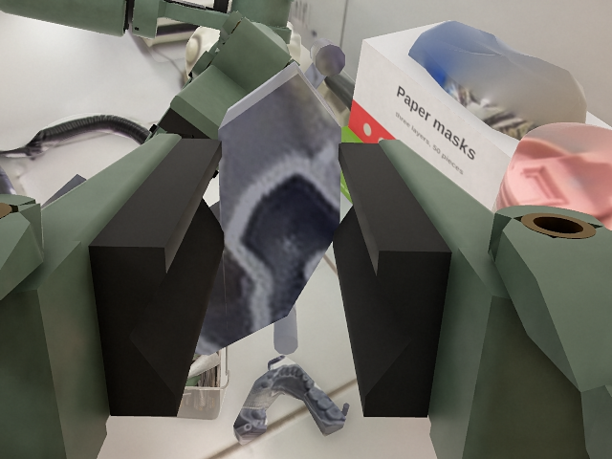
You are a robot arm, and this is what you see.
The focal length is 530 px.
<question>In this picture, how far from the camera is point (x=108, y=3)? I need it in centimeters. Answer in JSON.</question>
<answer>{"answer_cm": 41.9}</answer>
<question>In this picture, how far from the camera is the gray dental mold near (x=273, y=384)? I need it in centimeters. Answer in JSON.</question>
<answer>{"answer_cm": 41.4}</answer>
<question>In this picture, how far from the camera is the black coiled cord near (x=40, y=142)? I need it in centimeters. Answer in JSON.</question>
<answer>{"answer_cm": 58.6}</answer>
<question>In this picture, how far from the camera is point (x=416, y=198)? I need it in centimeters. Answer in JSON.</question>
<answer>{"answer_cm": 7.1}</answer>
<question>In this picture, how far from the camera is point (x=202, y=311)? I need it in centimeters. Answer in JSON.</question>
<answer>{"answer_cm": 7.9}</answer>
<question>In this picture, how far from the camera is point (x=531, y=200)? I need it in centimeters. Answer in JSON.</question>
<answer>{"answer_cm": 27.3}</answer>
